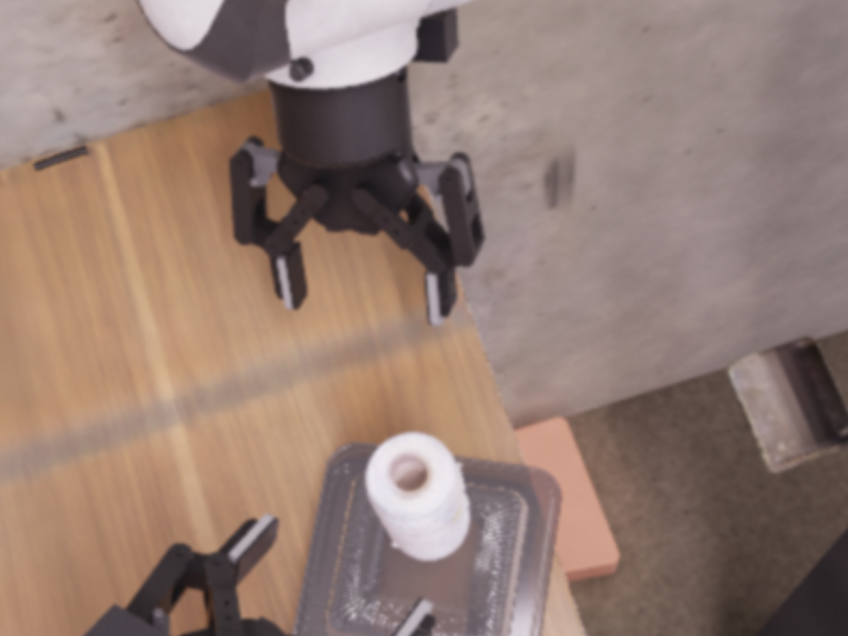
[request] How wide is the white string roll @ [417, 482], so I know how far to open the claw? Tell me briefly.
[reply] Best guess: 50 millimetres.
